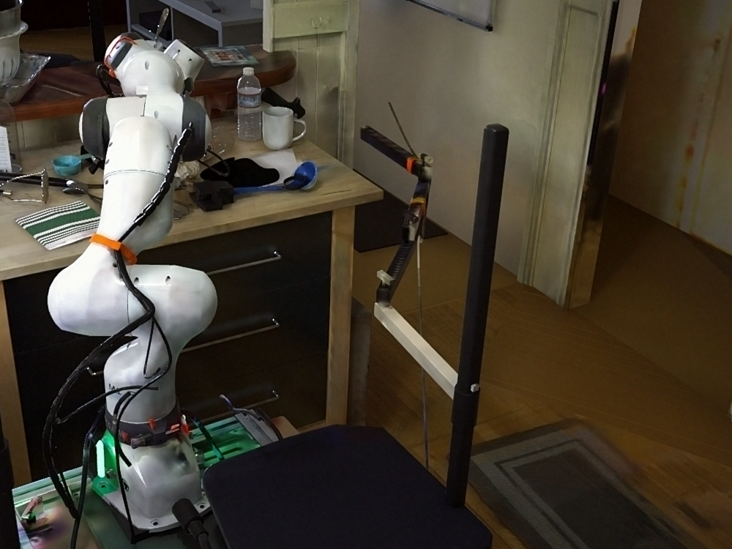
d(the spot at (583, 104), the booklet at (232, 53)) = 4.3 feet.
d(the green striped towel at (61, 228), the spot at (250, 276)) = 1.5 feet.
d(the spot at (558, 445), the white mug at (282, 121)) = 4.3 feet.
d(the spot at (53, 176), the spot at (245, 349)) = 2.1 feet.
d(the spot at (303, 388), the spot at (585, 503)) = 2.9 feet.
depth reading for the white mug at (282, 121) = 8.8 feet.
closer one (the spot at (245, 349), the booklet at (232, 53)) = The spot at (245, 349).
